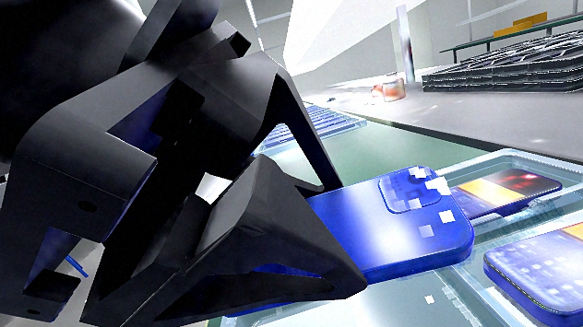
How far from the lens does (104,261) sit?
2.99 inches

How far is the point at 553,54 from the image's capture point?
1.580ft

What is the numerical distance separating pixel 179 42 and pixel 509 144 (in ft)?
1.245

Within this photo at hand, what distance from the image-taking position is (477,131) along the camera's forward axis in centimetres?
35.7

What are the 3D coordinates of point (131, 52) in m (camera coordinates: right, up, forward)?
(-0.031, 0.022, 0.053)

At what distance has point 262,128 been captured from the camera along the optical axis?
120 millimetres

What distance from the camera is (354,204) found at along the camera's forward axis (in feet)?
0.403

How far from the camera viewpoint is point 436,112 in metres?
0.528

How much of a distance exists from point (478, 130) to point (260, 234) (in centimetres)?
44.2

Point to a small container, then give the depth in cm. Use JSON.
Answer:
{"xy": [393, 85], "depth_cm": 80.9}

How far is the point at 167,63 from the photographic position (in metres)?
0.059

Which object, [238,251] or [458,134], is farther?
[458,134]

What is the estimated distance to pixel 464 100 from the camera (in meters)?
0.551

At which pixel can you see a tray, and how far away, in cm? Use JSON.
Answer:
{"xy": [344, 129], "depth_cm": 67.3}

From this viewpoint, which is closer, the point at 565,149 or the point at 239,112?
the point at 239,112

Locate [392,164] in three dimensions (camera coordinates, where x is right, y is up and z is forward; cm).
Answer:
(16.7, -0.2, 37.9)

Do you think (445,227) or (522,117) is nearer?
(445,227)

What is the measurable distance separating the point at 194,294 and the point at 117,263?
0.023 meters
